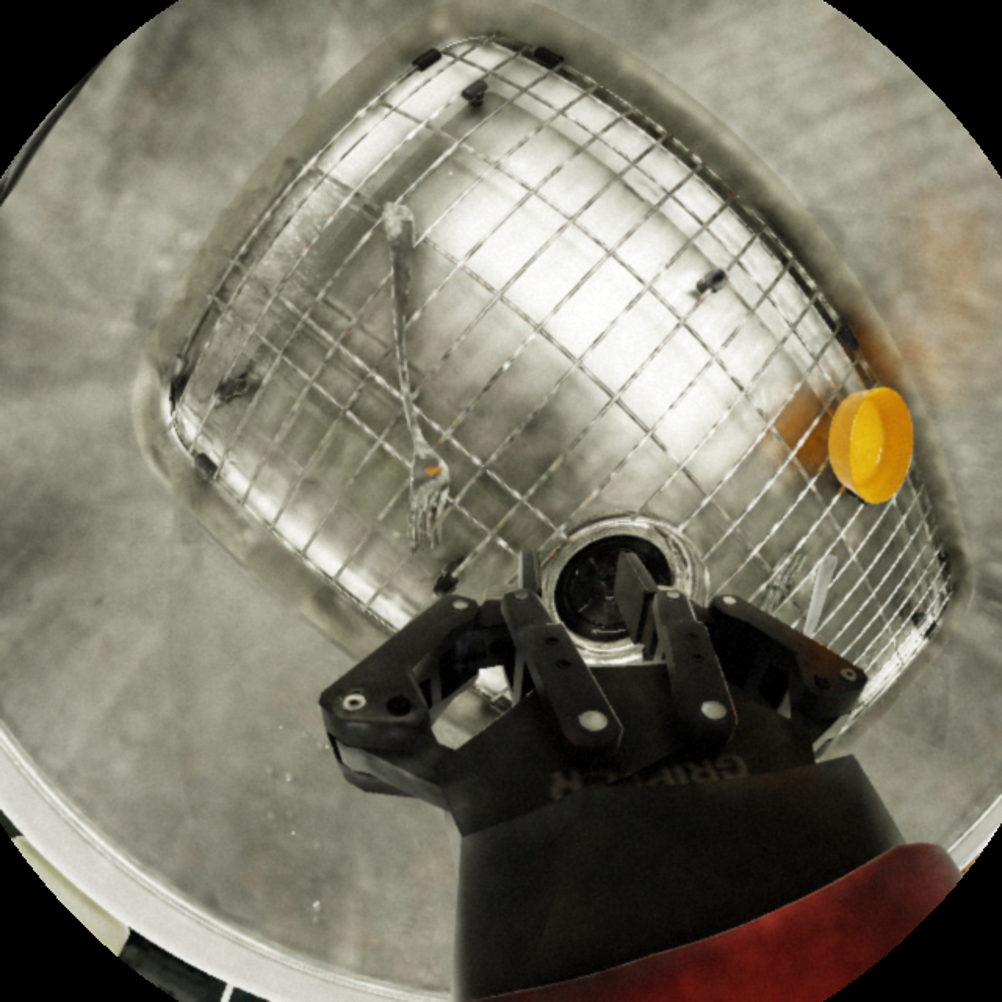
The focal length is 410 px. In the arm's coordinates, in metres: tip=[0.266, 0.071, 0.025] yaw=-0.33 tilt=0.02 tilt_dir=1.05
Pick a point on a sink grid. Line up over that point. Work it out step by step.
Sink grid: pixel (476, 97)
Going straight down, the gripper lands at: (559, 528)
Offset right in the image ≈ -0.054 m
Offset up in the image ≈ 0.260 m
Image right, in the arm's axes = (cos(yaw), sin(yaw)) = (cos(-0.33), sin(-0.33)) = (0.946, -0.324)
Image up, in the arm's axes = (-sin(yaw), cos(yaw)) = (0.324, 0.946)
Move = offset right × image right + offset up × image up = -0.054 × (0.946, -0.324) + 0.260 × (0.324, 0.946) = (0.033, 0.263) m
New position = tip + move = (0.266, 0.071) + (0.033, 0.263) = (0.299, 0.334) m
Length of the move = √(0.033² + 0.263²) = 0.265 m
Lined up before the move (within 0.02 m)? 0.265 ≥ 0.02, so no
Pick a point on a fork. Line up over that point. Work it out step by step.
Fork: pixel (401, 219)
Going straight down, the gripper lands at: (559, 528)
Offset right in the image ≈ -0.089 m
Offset up in the image ≈ 0.167 m
Image right, in the arm's axes = (cos(yaw), sin(yaw)) = (cos(-0.33), sin(-0.33)) = (0.946, -0.324)
Image up, in the arm's axes = (-sin(yaw), cos(yaw)) = (0.324, 0.946)
Move = offset right × image right + offset up × image up = -0.089 × (0.946, -0.324) + 0.167 × (0.324, 0.946) = (-0.030, 0.187) m
New position = tip + move = (0.266, 0.071) + (-0.030, 0.187) = (0.236, 0.258) m
Length of the move = √((-0.030)² + 0.187²) = 0.189 m
Lined up before the move (within 0.02 m)? 0.189 ≥ 0.02, so no
